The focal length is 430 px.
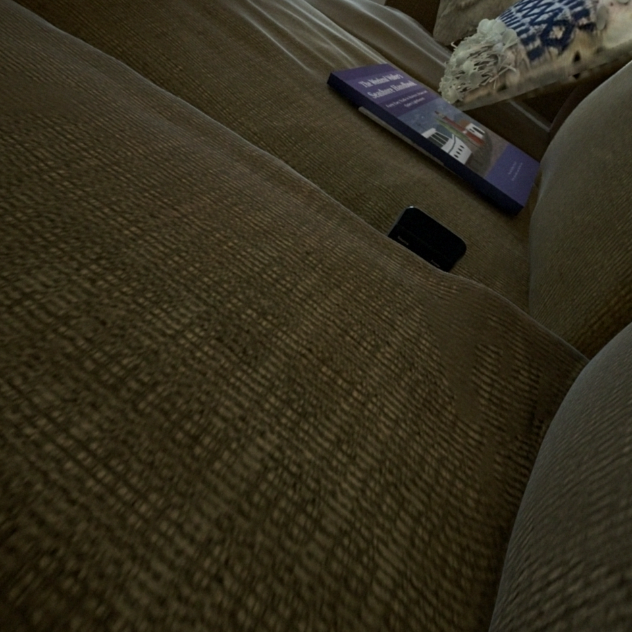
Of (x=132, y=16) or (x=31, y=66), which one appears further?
(x=132, y=16)

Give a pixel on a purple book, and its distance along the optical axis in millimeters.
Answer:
[393,99], 452 millimeters

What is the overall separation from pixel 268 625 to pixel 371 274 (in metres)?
0.15

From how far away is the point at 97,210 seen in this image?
0.17m

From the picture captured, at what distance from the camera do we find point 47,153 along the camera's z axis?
18.0cm

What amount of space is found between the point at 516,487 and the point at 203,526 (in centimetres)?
12.0

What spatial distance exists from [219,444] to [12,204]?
118 millimetres

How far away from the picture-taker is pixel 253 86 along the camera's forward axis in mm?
379

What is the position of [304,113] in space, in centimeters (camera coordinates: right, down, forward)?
(-1.0, -18.0, 38.2)

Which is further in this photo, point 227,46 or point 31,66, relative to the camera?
point 227,46

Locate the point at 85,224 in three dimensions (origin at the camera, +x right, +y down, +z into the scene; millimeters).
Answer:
(-86, -34, 160)

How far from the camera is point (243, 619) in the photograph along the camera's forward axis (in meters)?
0.10

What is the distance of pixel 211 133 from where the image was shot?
0.26 metres

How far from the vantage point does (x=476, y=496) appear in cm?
15.5

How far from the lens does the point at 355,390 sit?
15.7 cm

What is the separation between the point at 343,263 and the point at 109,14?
33.0 cm

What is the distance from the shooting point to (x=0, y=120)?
18.4 centimetres

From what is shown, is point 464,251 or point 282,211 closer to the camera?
point 282,211
